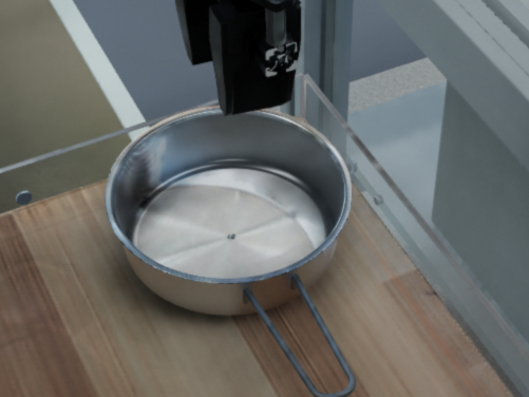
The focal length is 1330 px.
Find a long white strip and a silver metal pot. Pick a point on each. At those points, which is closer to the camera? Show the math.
Long white strip: at (84, 38), depth ≈ 75.8 cm
Silver metal pot: at (182, 235), depth ≈ 54.5 cm
Comparison: 54.5 < 75.8
Closer: silver metal pot
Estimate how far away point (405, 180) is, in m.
1.025
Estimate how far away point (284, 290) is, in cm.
50.9
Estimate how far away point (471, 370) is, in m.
0.498
